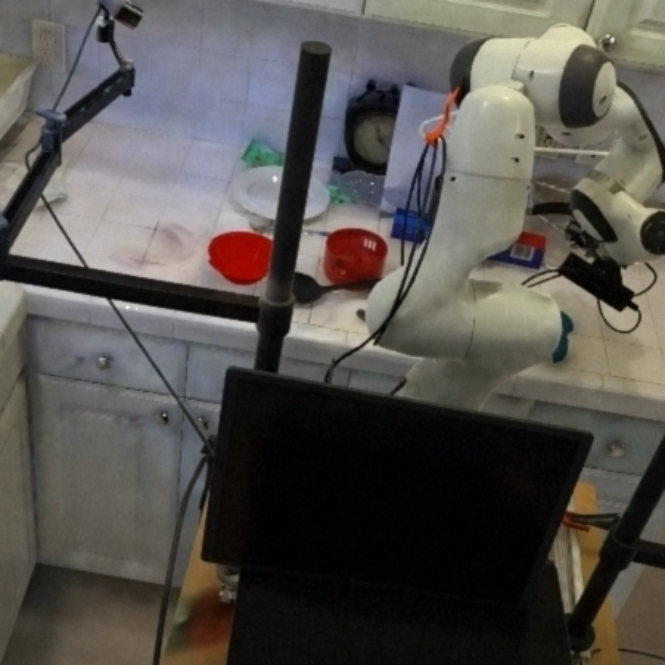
* **the cabinet door near (89, 456) depth value:** 2.0 meters
* **3D dist the red container near (348, 255) to the red bowl near (246, 249):** 0.2 meters
* **the red container near (348, 255) camera depth:** 2.0 meters
* **far object the red bowl near (246, 249) vs the surface at (429, 282):** The red bowl near (246, 249)
* **the surface at (75, 157)/the surface at (226, 547) farther from lens:** The surface at (75, 157)
* **the surface at (149, 367) depth estimate:** 1.8 meters
* **distance between the surface at (637, 15) and the cabinet door near (89, 456):** 1.3 meters
* **the surface at (645, 664) range from camera:** 2.4 meters
